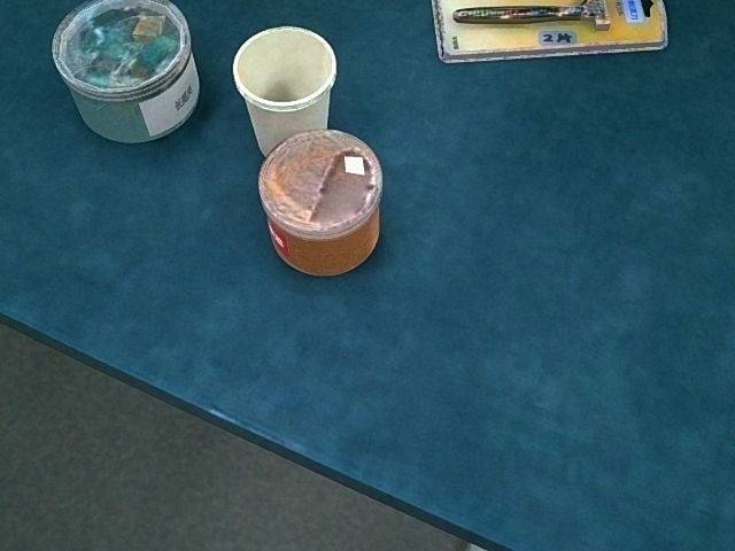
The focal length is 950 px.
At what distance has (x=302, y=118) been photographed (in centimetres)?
68.2

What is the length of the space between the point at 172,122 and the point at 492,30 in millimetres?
276

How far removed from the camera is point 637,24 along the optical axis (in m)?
0.798

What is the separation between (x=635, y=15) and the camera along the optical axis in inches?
31.63

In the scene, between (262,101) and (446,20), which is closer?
(262,101)

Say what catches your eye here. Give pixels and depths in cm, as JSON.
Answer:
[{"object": "white paper cup", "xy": [292, 93], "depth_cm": 74.6}, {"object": "clear round tub", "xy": [157, 118], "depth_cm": 73.0}]

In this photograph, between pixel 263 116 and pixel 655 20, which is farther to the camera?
pixel 655 20

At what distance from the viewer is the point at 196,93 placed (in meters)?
0.760

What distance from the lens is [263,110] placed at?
2.214 ft

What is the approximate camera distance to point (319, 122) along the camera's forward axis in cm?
70.3

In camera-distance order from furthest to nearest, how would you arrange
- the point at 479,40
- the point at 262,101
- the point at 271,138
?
the point at 479,40
the point at 271,138
the point at 262,101

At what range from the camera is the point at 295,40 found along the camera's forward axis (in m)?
0.700

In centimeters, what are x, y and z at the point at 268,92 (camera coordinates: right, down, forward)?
(-7.7, -14.2, 73.6)

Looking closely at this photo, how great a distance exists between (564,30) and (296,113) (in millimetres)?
264

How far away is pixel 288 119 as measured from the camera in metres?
0.679

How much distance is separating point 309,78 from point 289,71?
16mm

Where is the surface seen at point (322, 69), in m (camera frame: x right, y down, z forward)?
(-0.034, -0.153, 0.707)

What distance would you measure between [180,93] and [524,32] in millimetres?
289
